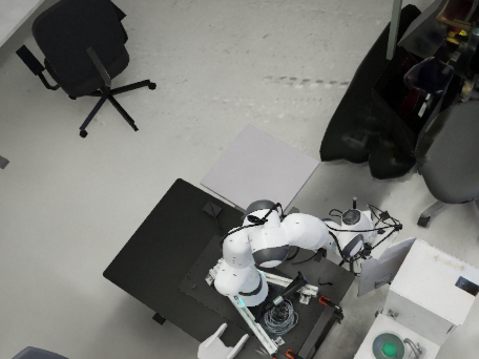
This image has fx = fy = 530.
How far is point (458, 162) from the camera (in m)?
2.72
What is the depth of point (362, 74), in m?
3.42
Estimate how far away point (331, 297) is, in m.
2.26
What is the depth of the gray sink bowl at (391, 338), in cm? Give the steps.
Real size ≈ 16.6 cm
Edge pixels: (370, 349), (407, 349)
Size in pixels = 407 − 370 = 37 px
Depth = focal length × real size / size in pixels = 530 × 16.6 / 37 = 237.8 cm
